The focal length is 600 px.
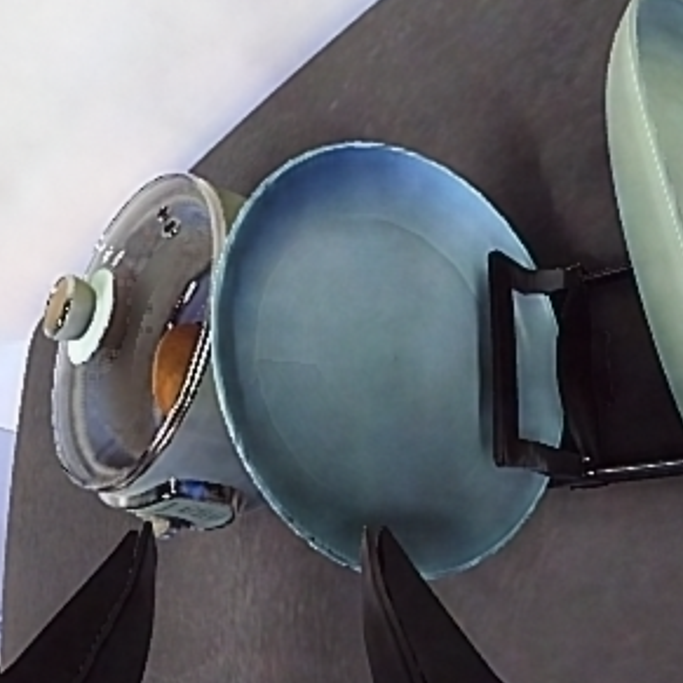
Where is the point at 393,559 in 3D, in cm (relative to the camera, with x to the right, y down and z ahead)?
(0.9, 3.6, 9.3)

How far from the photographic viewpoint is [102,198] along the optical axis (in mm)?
749

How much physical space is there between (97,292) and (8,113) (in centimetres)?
38.6

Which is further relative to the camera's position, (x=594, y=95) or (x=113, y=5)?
(x=113, y=5)

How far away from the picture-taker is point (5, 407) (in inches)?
54.63

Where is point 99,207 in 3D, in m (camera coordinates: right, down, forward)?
(-0.335, -0.182, 0.765)

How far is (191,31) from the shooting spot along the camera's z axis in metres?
0.540

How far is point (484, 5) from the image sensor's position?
426mm

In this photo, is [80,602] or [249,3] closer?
[80,602]

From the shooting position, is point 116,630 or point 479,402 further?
point 479,402

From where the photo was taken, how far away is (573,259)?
1.081ft

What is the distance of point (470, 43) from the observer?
1.405 ft

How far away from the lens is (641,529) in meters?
0.264

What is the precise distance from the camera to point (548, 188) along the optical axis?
352 mm

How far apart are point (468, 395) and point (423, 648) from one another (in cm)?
22.9

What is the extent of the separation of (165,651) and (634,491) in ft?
1.409

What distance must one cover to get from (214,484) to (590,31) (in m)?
0.393
